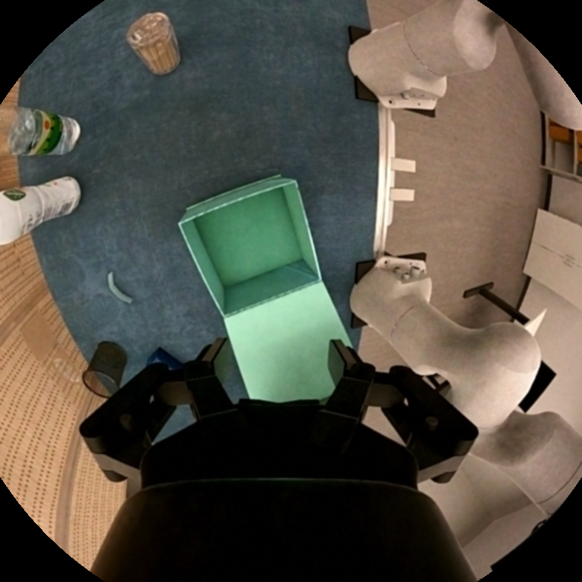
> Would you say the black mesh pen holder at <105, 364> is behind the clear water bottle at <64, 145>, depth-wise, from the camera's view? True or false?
True
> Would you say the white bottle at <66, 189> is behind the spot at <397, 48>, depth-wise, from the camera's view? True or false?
True
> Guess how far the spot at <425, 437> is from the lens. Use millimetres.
Depth: 64 millimetres.
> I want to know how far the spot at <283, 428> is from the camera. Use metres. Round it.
About 0.07 metres.
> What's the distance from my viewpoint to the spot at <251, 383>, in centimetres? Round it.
Maybe 32 centimetres.
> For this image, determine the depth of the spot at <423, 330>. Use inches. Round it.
13 inches or so.
